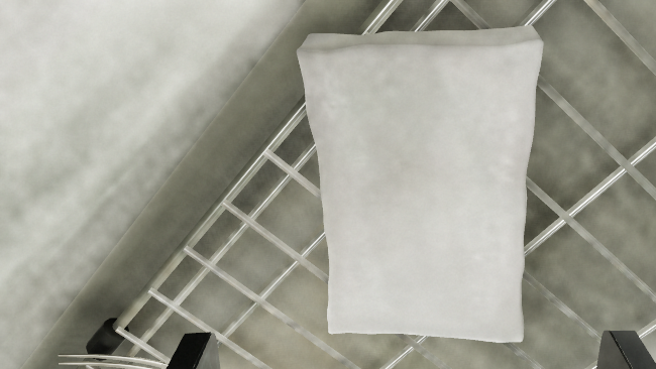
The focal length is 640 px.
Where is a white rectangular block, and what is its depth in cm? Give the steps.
Position in the image: (436, 235)
Opposite edges: (419, 31), (431, 335)
Span in the image = √((431 - 419)² + (335 - 31)²) = 304 px
True span ≈ 10.5 cm
Distance from the camera = focal length × true span / span in the image = 640 × 10.5 / 304 = 22.1 cm
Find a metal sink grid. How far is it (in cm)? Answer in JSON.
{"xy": [112, 340], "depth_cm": 27.1}
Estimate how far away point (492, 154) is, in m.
0.20
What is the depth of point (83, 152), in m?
0.09
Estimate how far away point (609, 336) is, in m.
0.14
